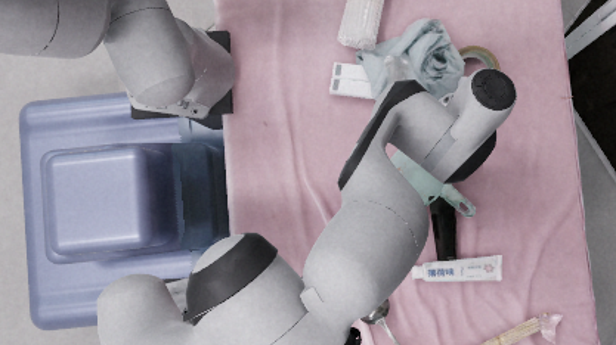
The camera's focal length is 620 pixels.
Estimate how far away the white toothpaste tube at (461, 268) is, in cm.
128.7
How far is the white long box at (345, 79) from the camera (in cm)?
128.8
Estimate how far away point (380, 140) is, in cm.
82.3
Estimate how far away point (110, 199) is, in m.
1.246
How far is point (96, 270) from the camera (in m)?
1.616
